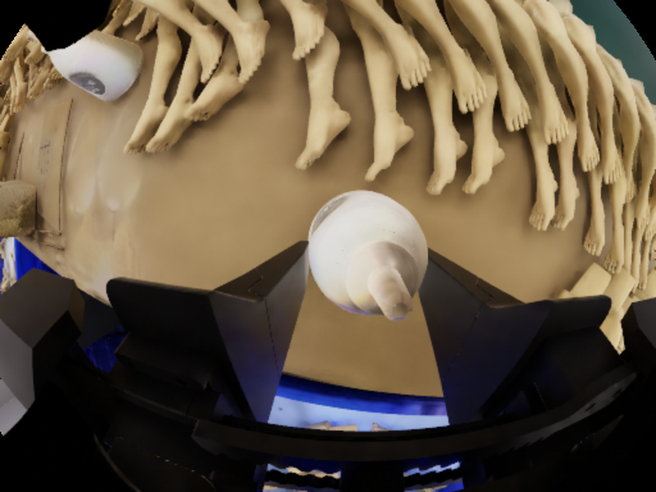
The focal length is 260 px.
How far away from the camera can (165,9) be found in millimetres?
86

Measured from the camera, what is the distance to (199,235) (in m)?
0.16

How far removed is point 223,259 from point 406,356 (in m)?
0.14

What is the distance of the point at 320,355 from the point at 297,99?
0.17 meters

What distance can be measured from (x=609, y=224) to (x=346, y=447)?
0.28 m

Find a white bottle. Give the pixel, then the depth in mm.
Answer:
(328,237), 73 mm

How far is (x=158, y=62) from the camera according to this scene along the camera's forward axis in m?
0.12

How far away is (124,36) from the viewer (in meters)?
0.13

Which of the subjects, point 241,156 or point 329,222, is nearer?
point 329,222

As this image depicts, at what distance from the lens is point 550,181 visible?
0.391ft

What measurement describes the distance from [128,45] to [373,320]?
0.28 meters

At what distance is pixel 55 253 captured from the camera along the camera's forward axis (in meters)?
0.17

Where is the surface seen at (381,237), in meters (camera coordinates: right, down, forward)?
(0.013, -0.002, 0.061)

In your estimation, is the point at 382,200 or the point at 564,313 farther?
the point at 382,200

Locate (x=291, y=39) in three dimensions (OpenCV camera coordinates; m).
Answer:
(-0.024, -0.135, 0.130)

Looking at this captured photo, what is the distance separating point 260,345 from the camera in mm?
61

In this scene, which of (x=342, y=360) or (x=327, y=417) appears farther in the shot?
(x=327, y=417)

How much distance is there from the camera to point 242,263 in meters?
0.16
